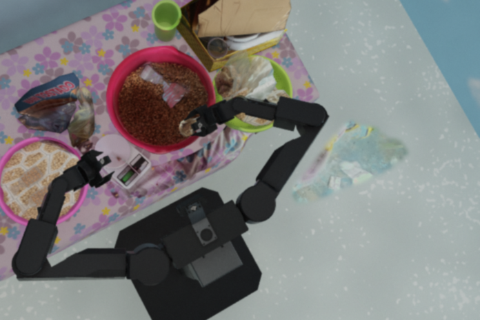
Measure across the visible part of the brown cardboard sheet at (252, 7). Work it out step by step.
Real span ≈ 38.4 cm
Opposite edges: (199, 13), (290, 4)
Span in the image = sqrt((290 - 199)^2 + (13 - 4)^2) = 91 px
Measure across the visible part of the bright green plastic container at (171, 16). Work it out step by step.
Real span ≈ 11.0 cm
Opposite edges: (152, 20), (180, 20)
Span in the image = 180 - 152 = 28 px
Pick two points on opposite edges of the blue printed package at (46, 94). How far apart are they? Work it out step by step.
Real span ≈ 27.2 cm
Opposite edges: (14, 104), (79, 85)
Span in the image = sqrt((79 - 14)^2 + (104 - 85)^2) = 68 px
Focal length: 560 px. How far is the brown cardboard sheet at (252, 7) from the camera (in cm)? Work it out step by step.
Distance = focal length * real span / span in the image = 560 * 38.4 / 91 = 236.3 cm
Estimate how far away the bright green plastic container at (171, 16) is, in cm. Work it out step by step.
Distance = focal length * real span / span in the image = 560 * 11.0 / 28 = 220.0 cm
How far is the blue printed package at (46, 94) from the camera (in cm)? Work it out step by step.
Distance = focal length * real span / span in the image = 560 * 27.2 / 68 = 224.0 cm
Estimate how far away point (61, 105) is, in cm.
222.9
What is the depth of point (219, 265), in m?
1.879
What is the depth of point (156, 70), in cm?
227.7
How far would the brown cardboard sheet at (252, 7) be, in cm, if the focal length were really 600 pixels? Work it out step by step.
Distance = focal length * real span / span in the image = 600 * 38.4 / 91 = 253.2 cm
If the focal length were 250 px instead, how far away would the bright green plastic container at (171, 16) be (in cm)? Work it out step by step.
Distance = focal length * real span / span in the image = 250 * 11.0 / 28 = 98.2 cm
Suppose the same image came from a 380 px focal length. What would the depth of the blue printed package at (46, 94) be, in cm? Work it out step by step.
Distance = focal length * real span / span in the image = 380 * 27.2 / 68 = 152.0 cm
